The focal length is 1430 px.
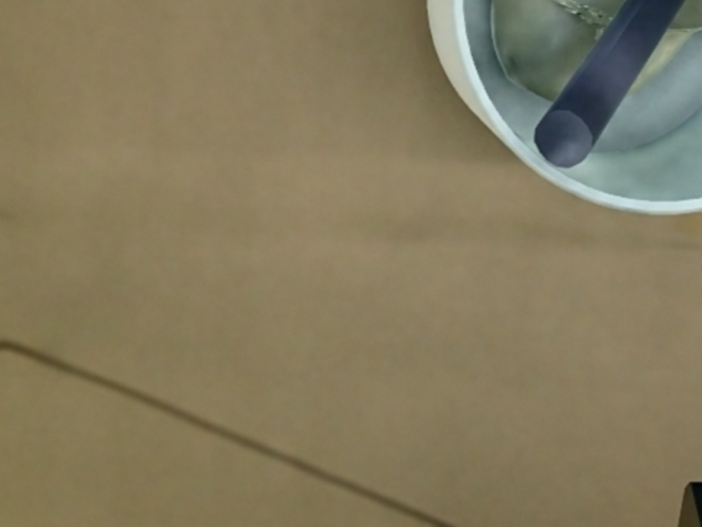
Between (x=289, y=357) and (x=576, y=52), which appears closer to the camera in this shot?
(x=576, y=52)

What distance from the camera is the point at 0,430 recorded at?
1.225 feet

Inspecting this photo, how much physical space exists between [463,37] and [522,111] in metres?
0.089

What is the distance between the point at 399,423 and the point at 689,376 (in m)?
0.076

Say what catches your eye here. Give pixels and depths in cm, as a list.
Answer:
- dark cylindrical rod (592, 106): 27.2 cm

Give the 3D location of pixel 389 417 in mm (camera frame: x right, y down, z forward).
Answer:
(10, 40, 373)

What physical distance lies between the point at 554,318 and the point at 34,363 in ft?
0.441

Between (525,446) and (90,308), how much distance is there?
0.387 ft

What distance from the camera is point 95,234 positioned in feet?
1.195

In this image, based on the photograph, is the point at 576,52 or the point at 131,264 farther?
the point at 131,264

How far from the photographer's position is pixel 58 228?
364 millimetres

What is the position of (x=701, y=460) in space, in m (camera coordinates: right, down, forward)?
(0.092, 0.052, 0.376)

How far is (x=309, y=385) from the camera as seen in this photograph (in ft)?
1.219

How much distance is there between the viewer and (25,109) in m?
0.359

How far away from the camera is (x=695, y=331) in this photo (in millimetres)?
370

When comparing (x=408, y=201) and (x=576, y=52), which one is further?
(x=408, y=201)

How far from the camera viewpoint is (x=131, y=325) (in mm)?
369

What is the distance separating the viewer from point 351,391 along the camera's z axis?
1.220 feet
